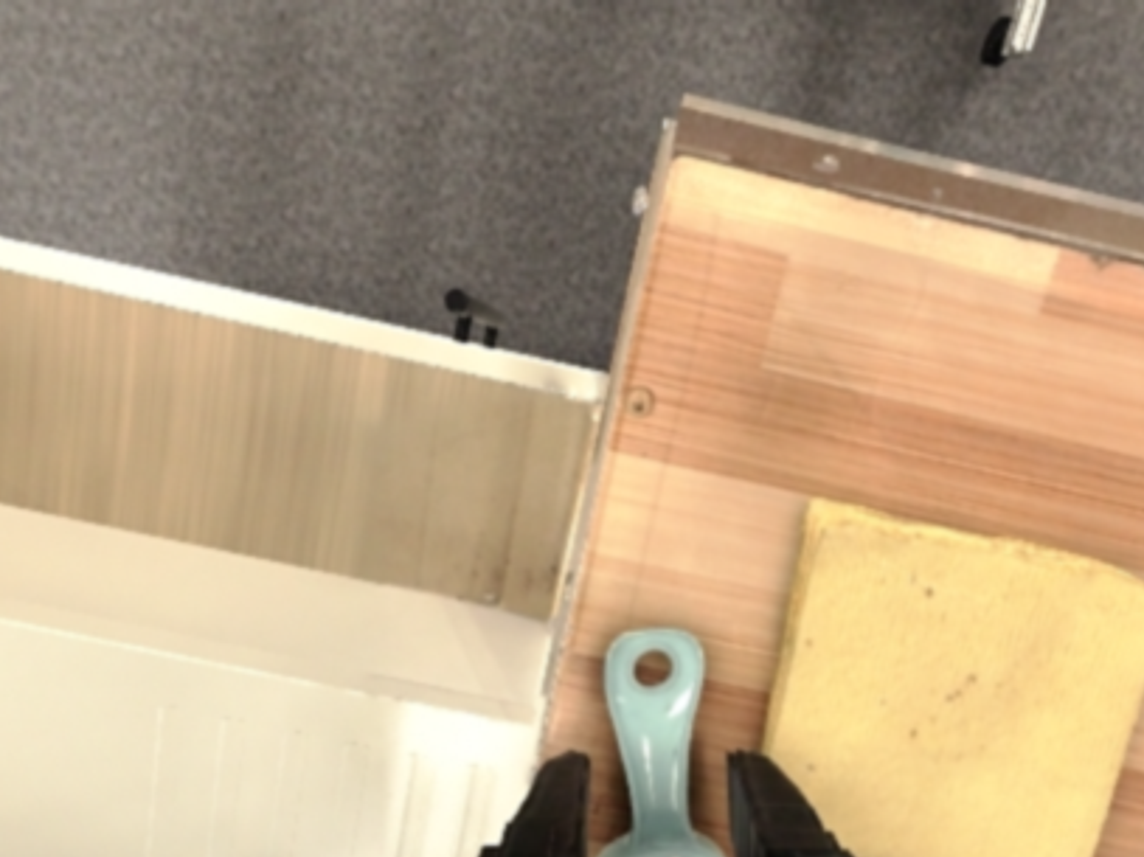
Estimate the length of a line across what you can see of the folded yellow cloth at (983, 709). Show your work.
Physical size ≈ 10.5 cm
Endpoints: (778, 665), (1129, 741)
Apparent size = √((1129 − 778)² + (741 − 665)²) = 359 px
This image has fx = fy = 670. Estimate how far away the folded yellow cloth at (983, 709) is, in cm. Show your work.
Depth = focal length × physical size / apparent size = 670 × 10.5 / 359 = 19.6 cm
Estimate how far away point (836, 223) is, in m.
0.177
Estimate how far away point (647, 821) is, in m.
0.192
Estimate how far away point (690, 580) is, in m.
0.195
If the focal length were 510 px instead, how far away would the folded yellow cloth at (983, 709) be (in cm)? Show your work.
Depth = focal length × physical size / apparent size = 510 × 10.5 / 359 = 14.9 cm
